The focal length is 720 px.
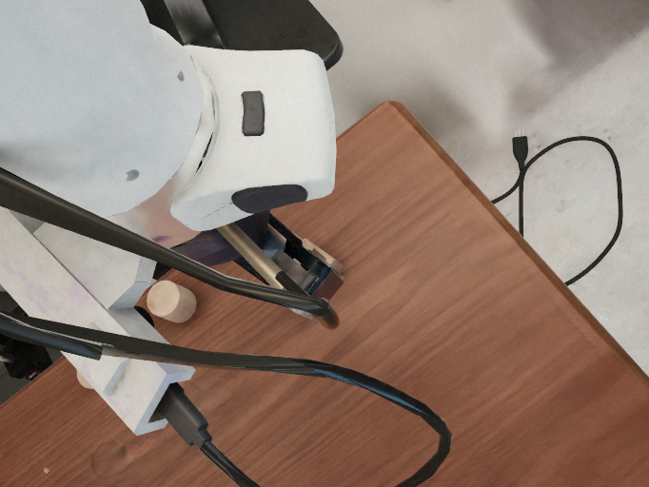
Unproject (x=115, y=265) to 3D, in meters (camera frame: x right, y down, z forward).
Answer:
(-0.096, 0.010, 0.330)

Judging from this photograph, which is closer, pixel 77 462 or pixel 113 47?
pixel 113 47

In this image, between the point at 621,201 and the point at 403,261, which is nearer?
the point at 403,261

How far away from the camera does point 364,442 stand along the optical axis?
0.513m

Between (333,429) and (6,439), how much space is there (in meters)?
0.287

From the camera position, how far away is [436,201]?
548mm

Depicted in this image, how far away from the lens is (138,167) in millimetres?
268

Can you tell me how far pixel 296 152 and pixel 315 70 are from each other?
4.0 cm

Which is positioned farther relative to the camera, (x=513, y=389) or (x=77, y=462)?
(x=77, y=462)

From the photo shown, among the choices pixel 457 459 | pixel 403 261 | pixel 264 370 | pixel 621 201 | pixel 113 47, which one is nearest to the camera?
pixel 113 47

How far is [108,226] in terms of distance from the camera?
8.61 inches

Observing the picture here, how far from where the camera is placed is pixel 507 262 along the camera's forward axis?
1.702ft

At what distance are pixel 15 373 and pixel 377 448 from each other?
0.389 meters

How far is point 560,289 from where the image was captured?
1.651ft

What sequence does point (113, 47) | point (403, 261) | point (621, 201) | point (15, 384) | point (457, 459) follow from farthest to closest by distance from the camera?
point (15, 384) → point (621, 201) → point (403, 261) → point (457, 459) → point (113, 47)

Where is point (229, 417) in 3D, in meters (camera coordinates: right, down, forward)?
(-0.072, 0.133, 0.549)

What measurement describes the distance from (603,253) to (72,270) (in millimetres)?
1067

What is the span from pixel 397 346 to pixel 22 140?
35.2cm

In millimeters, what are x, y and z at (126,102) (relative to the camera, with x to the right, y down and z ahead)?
(-67, -48, 241)

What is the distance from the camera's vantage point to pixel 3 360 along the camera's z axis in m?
0.689

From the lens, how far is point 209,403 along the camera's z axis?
55.7 cm

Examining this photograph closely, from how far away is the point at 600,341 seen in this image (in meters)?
0.485

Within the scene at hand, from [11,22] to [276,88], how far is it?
0.128 meters
